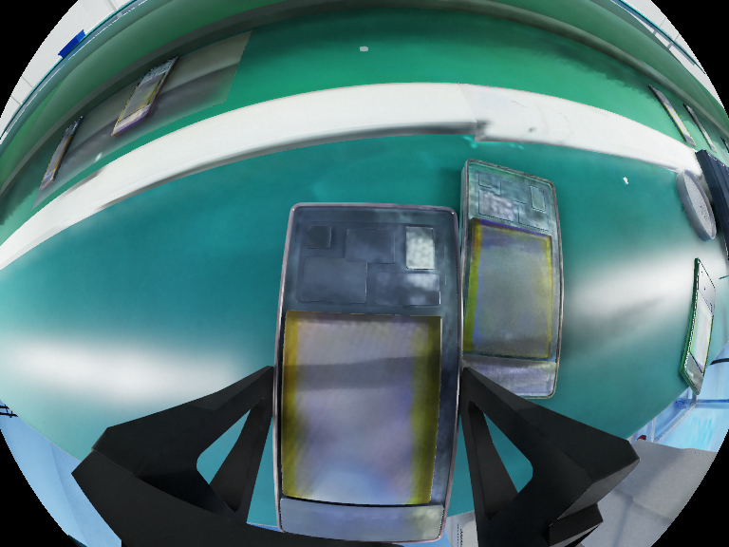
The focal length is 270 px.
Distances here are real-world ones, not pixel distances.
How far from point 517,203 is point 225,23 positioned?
51.9 cm

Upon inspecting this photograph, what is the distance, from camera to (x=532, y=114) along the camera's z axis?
7.76 inches

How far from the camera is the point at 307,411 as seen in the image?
102 mm

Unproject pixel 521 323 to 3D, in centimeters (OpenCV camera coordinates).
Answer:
(10.0, 3.2, 15.2)

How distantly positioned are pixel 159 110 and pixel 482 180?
15.64 inches

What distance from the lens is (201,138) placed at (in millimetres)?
201

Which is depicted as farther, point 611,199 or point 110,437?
point 611,199

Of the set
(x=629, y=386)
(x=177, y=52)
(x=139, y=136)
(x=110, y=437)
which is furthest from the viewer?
(x=177, y=52)

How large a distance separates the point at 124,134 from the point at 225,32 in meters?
0.233

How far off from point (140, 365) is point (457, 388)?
23.9cm

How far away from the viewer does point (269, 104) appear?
0.206 meters

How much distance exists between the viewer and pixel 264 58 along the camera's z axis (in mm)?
257

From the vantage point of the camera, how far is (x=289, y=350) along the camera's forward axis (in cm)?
10.8

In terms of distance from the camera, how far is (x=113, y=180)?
19.9 centimetres

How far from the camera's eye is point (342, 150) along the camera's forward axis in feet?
0.680

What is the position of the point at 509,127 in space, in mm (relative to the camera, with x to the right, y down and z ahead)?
(129, -130, 195)

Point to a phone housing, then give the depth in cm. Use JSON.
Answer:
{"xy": [395, 377], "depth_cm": 10.5}
